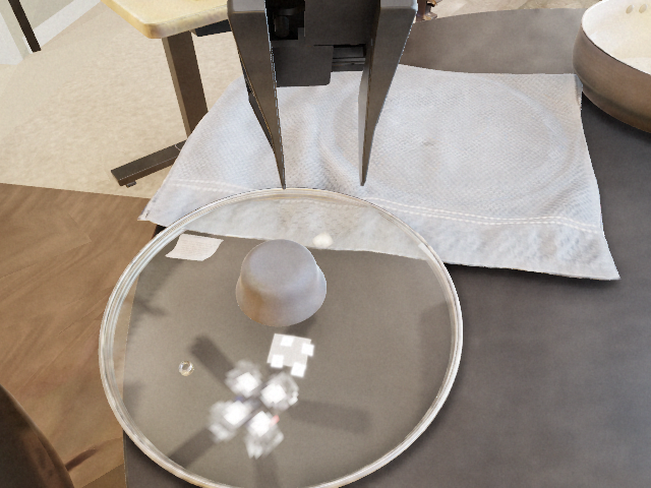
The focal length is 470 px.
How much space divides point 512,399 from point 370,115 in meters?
0.210

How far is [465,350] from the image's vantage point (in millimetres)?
345

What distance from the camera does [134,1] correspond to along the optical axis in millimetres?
656

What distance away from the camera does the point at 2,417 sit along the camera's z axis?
0.603 m

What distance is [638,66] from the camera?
2.063 ft

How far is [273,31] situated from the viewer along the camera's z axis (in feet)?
1.038

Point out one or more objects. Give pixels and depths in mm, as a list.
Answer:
- lid (295, 390): 297 mm

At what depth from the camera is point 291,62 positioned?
0.320 metres

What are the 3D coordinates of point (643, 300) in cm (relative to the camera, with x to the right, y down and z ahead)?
(24.9, 4.4, 37.5)

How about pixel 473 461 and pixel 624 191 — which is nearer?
pixel 473 461

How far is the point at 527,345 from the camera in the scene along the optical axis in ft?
1.140

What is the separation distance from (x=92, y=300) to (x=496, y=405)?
4.085ft

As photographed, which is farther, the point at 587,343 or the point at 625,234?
the point at 625,234

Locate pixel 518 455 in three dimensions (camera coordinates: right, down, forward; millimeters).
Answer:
(119, 131, 294)

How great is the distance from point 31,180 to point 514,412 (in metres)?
1.827

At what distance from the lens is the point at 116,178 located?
5.206 ft

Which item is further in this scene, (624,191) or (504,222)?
(624,191)

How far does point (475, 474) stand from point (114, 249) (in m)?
1.366
